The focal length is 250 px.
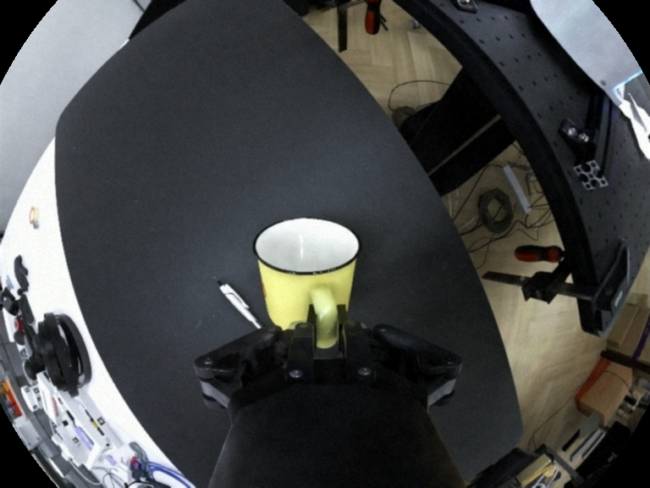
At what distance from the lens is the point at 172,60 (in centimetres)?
33.9

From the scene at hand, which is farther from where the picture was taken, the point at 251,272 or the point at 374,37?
the point at 374,37

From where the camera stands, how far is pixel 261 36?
1.084 feet

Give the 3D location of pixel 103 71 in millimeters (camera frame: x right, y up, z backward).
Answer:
(-585, 455, -354)

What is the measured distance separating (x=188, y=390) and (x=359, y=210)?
39.1cm

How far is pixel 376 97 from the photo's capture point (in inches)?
41.84

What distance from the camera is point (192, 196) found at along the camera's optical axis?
1.069 feet

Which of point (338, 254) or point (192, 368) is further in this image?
point (192, 368)

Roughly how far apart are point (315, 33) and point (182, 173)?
1.075 ft

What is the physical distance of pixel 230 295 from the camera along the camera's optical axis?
30.9 cm

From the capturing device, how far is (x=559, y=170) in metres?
0.149

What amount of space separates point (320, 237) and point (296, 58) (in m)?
0.303

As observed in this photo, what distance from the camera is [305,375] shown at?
0.284ft

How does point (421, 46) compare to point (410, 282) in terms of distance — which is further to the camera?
point (421, 46)

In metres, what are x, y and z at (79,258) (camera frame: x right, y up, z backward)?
(-0.507, -0.031, -0.337)

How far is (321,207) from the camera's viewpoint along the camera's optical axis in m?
0.317

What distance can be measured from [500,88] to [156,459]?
91.1cm
